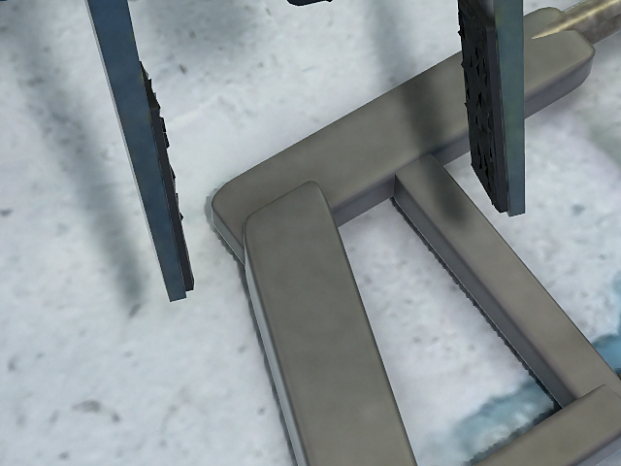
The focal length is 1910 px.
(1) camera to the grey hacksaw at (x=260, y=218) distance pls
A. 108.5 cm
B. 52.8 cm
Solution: B. 52.8 cm
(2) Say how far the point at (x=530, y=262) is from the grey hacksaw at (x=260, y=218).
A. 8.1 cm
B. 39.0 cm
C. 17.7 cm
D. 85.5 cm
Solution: A. 8.1 cm
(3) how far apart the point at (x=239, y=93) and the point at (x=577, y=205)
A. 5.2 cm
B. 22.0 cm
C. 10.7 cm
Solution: C. 10.7 cm
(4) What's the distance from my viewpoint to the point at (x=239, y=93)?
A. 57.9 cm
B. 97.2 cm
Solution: A. 57.9 cm
